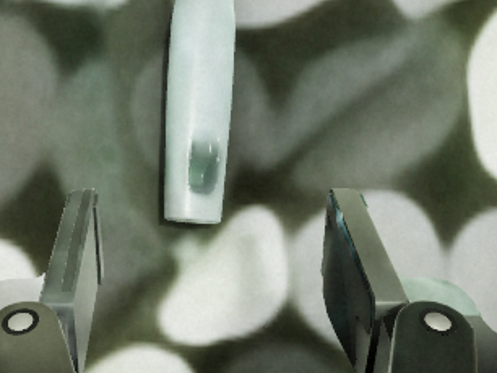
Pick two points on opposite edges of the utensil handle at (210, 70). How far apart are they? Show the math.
Real size ≈ 2.3 cm
Edges: (169, 69), (233, 72)
Size in pixels = √((233 − 169)² + (72 − 69)²) = 64 px
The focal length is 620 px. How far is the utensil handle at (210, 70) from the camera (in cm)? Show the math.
Distance = focal length × real size ÷ size in pixels = 620 × 2.3 ÷ 64 = 22.3 cm
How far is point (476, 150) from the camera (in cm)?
22.2
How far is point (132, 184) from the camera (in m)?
0.243
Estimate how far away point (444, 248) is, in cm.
21.5
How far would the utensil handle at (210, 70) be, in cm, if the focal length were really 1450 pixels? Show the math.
Distance = focal length × real size ÷ size in pixels = 1450 × 2.3 ÷ 64 = 52.1 cm
